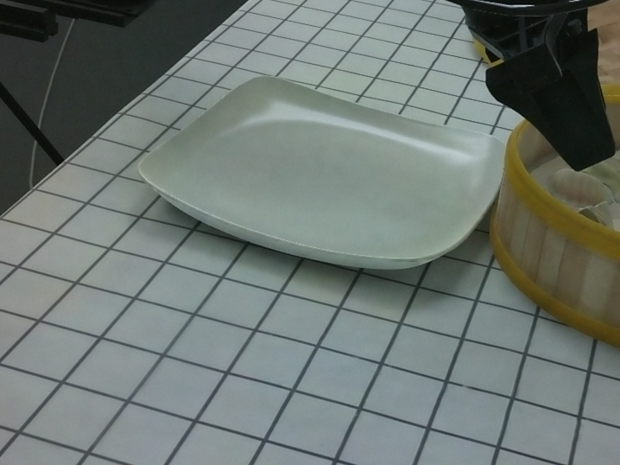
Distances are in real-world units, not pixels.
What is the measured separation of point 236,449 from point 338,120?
0.41 m

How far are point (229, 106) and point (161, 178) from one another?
13.2 cm

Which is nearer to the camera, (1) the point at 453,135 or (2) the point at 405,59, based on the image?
(1) the point at 453,135

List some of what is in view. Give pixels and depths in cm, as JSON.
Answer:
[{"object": "white plate", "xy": [255, 172], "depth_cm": 91.1}]

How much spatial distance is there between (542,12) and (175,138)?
0.49m

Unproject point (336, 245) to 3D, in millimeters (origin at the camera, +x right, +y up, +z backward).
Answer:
(18, -9, -833)

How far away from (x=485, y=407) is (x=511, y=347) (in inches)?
2.60

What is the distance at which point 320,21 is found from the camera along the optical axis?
4.021ft

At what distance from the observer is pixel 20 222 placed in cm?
82.5

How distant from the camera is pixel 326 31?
3.942 ft

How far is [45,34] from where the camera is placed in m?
1.16

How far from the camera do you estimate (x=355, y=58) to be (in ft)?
3.77

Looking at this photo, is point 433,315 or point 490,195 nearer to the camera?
point 433,315

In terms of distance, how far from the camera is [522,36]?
0.56m

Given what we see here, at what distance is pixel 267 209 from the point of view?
2.838 feet

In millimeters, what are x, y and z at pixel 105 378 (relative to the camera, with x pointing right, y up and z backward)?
(-113, -81, -691)

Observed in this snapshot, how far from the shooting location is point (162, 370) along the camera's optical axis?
2.304ft

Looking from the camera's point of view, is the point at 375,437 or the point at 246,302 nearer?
the point at 375,437
